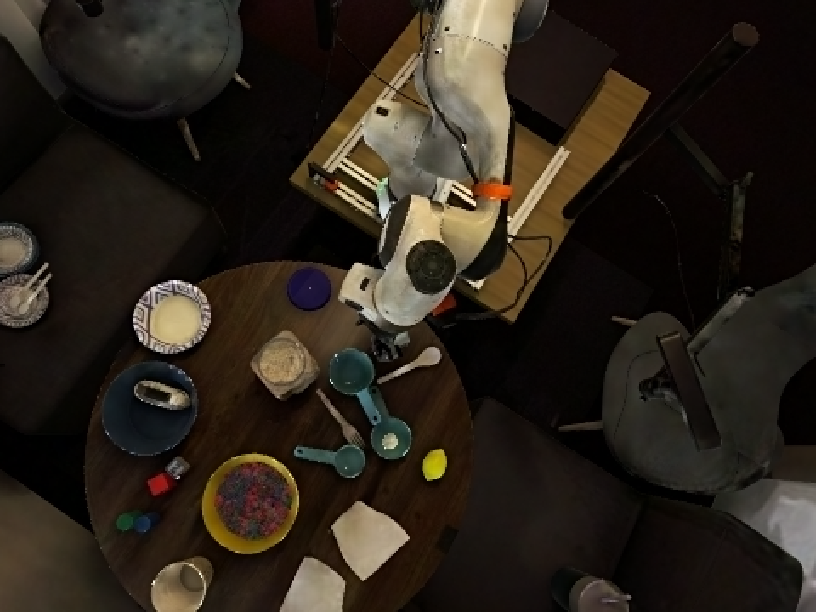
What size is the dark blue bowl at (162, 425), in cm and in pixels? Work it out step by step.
Real span ≈ 17.4 cm
Opposite edges: (149, 362), (149, 455)
Span in pixels = 455 − 362 = 93 px
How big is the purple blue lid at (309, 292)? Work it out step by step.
Real span ≈ 9.5 cm
Opposite edges: (309, 267), (309, 311)
Span in pixels = 311 − 267 = 44 px
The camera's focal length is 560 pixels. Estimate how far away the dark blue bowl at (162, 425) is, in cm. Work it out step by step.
Distance = focal length × real span ÷ span in pixels = 560 × 17.4 ÷ 93 = 104.8 cm
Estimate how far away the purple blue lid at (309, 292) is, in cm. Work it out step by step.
Distance = focal length × real span ÷ span in pixels = 560 × 9.5 ÷ 44 = 120.9 cm
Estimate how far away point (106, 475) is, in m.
1.077
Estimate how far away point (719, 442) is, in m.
0.779
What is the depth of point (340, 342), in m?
1.179
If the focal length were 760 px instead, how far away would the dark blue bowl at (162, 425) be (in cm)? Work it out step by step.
Distance = focal length × real span ÷ span in pixels = 760 × 17.4 ÷ 93 = 142.2 cm
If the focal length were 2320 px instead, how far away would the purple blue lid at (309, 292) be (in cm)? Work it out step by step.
Distance = focal length × real span ÷ span in pixels = 2320 × 9.5 ÷ 44 = 500.9 cm
